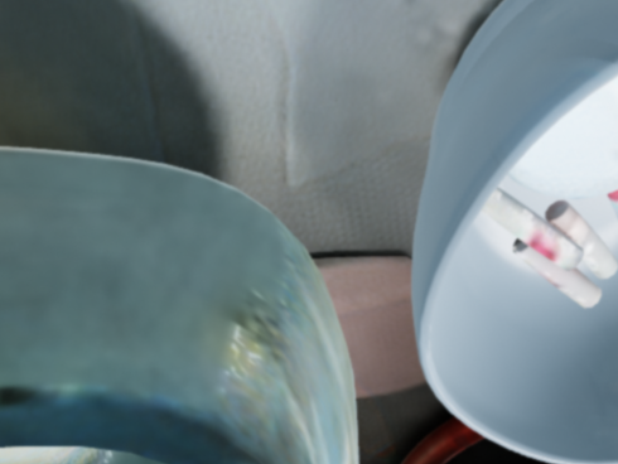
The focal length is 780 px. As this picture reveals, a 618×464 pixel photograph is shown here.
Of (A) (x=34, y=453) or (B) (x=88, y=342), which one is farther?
(A) (x=34, y=453)

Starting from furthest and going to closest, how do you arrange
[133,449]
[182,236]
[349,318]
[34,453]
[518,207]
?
[349,318] > [518,207] > [34,453] > [182,236] > [133,449]

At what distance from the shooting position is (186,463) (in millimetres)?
91

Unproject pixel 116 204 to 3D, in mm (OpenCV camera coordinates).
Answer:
(-31, -4, 129)

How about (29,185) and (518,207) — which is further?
(518,207)

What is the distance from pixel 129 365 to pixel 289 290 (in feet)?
0.135

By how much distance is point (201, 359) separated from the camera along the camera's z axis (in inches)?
3.76

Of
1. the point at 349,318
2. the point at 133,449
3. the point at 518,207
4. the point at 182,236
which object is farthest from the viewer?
the point at 349,318

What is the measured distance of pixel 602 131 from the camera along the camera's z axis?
16.3cm

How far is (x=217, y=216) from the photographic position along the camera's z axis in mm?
135

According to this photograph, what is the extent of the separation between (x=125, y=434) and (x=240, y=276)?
0.036 metres

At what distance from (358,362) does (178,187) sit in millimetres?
106

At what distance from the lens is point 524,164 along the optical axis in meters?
0.175

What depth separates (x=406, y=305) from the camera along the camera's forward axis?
214 millimetres

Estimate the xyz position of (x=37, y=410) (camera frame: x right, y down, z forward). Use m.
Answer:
(-0.030, 0.020, 0.087)

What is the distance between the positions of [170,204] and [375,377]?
117 mm

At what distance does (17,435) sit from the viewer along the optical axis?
0.089m

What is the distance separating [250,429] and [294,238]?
6.0cm

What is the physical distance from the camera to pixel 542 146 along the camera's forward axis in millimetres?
170

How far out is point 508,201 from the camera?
0.603 feet

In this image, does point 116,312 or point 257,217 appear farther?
point 257,217

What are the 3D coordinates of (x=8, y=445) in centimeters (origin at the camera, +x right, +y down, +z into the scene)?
(-3.4, 2.4, 9.0)
